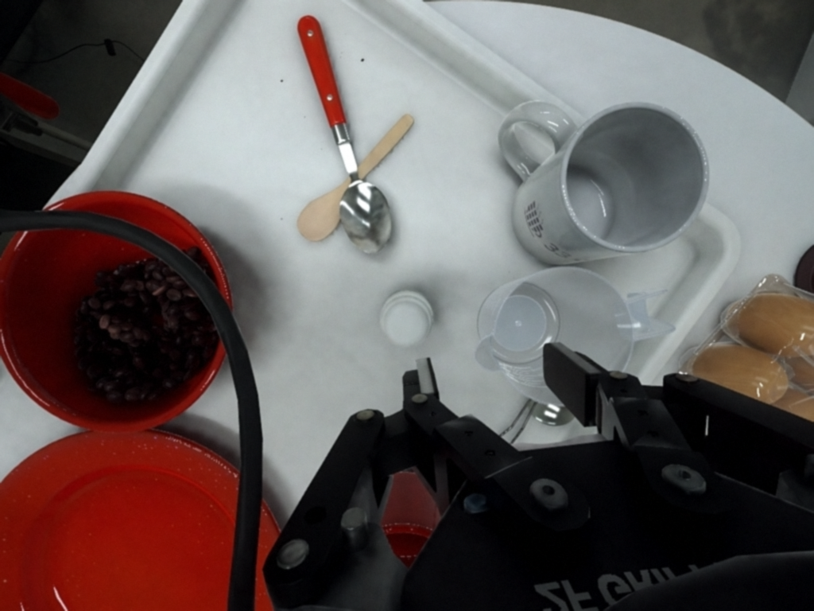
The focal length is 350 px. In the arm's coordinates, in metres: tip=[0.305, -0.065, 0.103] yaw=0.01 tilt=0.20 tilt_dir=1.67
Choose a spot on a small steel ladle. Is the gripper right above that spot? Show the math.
Small steel ladle: pixel (540, 415)
Going straight down, the gripper lands at: (453, 335)
Offset right in the image ≈ 0.064 m
Offset up in the image ≈ -0.075 m
Image right, in the arm's axes = (cos(yaw), sin(yaw)) = (cos(0.01), sin(0.01)) = (1.000, 0.010)
Image up, in the arm's axes = (-sin(yaw), cos(yaw)) = (-0.010, 1.000)
Move = offset right * image right + offset up * image up = 0.064 * (1.000, 0.010) + (-0.075) * (-0.010, 1.000) = (0.065, -0.074) m
Goal = tip + move = (0.305, -0.065) + (0.065, -0.074) = (0.370, -0.139) m
Distance to move = sqrt(0.065^2 + (-0.074)^2) = 0.098 m
Lined up (within 0.02 m)? 0.098 >= 0.02, so no
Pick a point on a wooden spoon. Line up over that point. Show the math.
Wooden spoon: pixel (316, 223)
Going straight down, the gripper lands at: (453, 335)
Offset right in the image ≈ -0.101 m
Offset up in the image ≈ 0.104 m
Image right, in the arm's axes = (cos(yaw), sin(yaw)) = (cos(0.01), sin(0.01)) = (1.000, 0.010)
Image up, in the arm's axes = (-sin(yaw), cos(yaw)) = (-0.010, 1.000)
Move = offset right * image right + offset up * image up = -0.101 * (1.000, 0.010) + 0.104 * (-0.010, 1.000) = (-0.102, 0.103) m
Goal = tip + move = (0.305, -0.065) + (-0.102, 0.103) = (0.203, 0.038) m
Distance to move = sqrt((-0.102)^2 + 0.103^2) = 0.145 m
Lined up before the move (within 0.02 m)? 0.145 >= 0.02, so no
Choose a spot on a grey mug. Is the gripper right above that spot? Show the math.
Grey mug: pixel (641, 173)
Going straight down, the gripper lands at: (453, 335)
Offset right in the image ≈ 0.131 m
Offset up in the image ≈ 0.101 m
Image right, in the arm's axes = (cos(yaw), sin(yaw)) = (cos(0.01), sin(0.01)) = (1.000, 0.010)
Image up, in the arm's axes = (-sin(yaw), cos(yaw)) = (-0.010, 1.000)
Move = offset right * image right + offset up * image up = 0.131 * (1.000, 0.010) + 0.101 * (-0.010, 1.000) = (0.130, 0.102) m
Goal = tip + move = (0.305, -0.065) + (0.130, 0.102) = (0.435, 0.037) m
Distance to move = sqrt(0.130^2 + 0.102^2) = 0.165 m
Lined up (within 0.02 m)? 0.165 >= 0.02, so no
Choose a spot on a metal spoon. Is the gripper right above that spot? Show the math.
Metal spoon: pixel (356, 211)
Going straight down, the gripper lands at: (453, 335)
Offset right in the image ≈ -0.068 m
Offset up in the image ≈ 0.110 m
Image right, in the arm's axes = (cos(yaw), sin(yaw)) = (cos(0.01), sin(0.01)) = (1.000, 0.010)
Image up, in the arm's axes = (-sin(yaw), cos(yaw)) = (-0.010, 1.000)
Move = offset right * image right + offset up * image up = -0.068 * (1.000, 0.010) + 0.110 * (-0.010, 1.000) = (-0.069, 0.109) m
Goal = tip + move = (0.305, -0.065) + (-0.069, 0.109) = (0.236, 0.044) m
Distance to move = sqrt((-0.069)^2 + 0.109^2) = 0.129 m
Lined up (within 0.02 m)? 0.129 >= 0.02, so no
